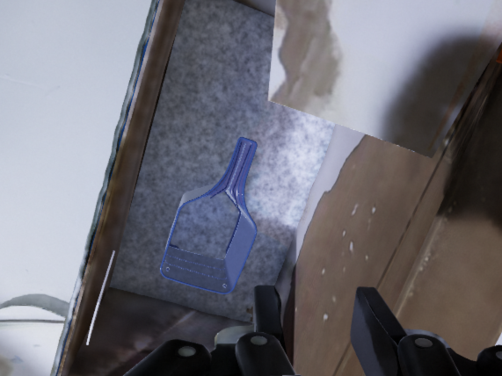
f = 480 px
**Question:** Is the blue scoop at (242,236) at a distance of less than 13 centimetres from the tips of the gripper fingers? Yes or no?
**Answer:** No.

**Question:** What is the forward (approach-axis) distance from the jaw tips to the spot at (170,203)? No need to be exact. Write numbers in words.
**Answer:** Twenty-seven centimetres.

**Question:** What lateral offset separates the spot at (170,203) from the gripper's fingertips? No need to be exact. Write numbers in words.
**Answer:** Left: nine centimetres.

